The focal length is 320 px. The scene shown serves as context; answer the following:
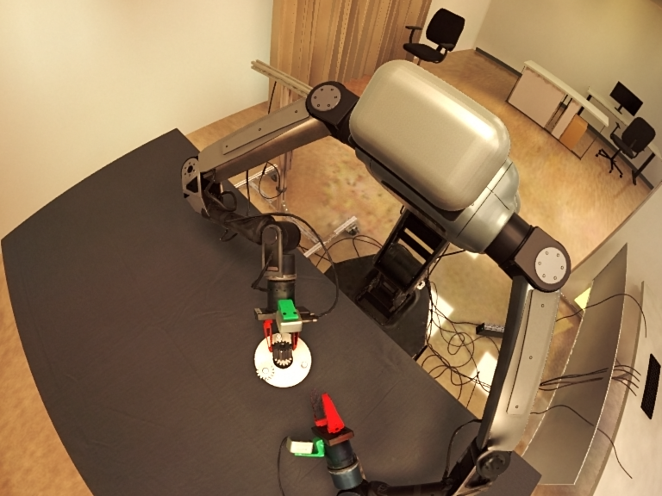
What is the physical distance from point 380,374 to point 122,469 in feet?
2.302

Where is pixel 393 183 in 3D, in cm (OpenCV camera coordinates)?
(10.6, -10.9, 52.1)

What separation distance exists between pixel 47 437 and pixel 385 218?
2.660m

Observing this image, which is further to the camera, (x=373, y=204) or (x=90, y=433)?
(x=373, y=204)

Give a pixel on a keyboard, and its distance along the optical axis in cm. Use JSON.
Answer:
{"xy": [650, 394], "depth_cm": 87.8}

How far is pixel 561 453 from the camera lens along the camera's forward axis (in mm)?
832

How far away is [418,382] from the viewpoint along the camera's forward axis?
0.751m

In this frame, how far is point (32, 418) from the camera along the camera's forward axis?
1063 mm

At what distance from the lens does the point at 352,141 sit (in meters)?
0.390

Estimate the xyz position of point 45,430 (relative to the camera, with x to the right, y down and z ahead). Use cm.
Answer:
(-163.3, 104.2, 105.7)

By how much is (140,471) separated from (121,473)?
0.190 ft

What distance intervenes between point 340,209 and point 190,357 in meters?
1.663

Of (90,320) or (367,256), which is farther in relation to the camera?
(367,256)

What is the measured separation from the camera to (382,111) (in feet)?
1.058

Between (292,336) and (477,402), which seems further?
(477,402)

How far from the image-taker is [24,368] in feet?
3.944

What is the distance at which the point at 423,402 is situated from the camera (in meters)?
0.722

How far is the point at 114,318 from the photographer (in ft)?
2.336
